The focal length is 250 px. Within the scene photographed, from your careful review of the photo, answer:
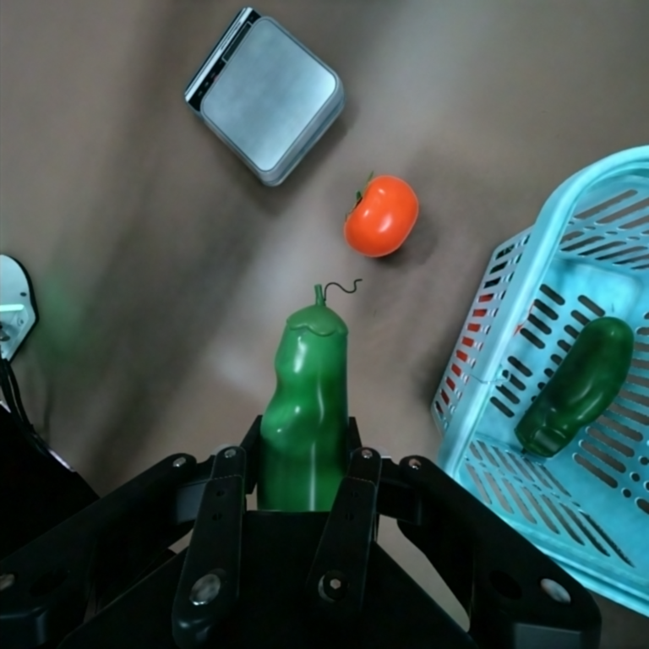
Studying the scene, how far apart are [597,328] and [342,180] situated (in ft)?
1.101

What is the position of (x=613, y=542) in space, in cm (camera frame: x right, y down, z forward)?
(23.0, 17.3, 19.8)

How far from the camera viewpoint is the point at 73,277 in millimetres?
440

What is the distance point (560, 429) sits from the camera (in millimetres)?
263

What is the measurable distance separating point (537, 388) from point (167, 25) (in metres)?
0.719

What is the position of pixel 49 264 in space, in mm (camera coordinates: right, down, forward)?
(-497, -109, 449)

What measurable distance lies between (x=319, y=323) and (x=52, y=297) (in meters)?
0.595

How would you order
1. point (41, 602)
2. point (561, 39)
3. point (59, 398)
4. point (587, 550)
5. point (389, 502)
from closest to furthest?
point (41, 602) < point (389, 502) < point (587, 550) < point (561, 39) < point (59, 398)

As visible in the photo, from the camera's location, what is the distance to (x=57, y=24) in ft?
1.355

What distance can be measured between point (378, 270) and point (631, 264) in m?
0.250

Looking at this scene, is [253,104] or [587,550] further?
[253,104]

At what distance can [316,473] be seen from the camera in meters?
0.117

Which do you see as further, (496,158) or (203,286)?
(203,286)

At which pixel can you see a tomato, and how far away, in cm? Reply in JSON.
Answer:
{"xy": [366, 231], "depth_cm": 24.9}

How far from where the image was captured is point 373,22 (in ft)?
1.023

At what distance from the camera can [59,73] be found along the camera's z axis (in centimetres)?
41.8

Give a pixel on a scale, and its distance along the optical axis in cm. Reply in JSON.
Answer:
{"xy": [292, 106], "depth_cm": 30.0}

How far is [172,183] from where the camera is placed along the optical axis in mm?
386

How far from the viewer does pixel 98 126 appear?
40.9 centimetres

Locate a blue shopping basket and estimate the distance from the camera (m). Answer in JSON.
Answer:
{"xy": [456, 428], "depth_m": 0.180}

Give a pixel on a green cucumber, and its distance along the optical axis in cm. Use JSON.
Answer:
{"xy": [291, 433], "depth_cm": 11.7}
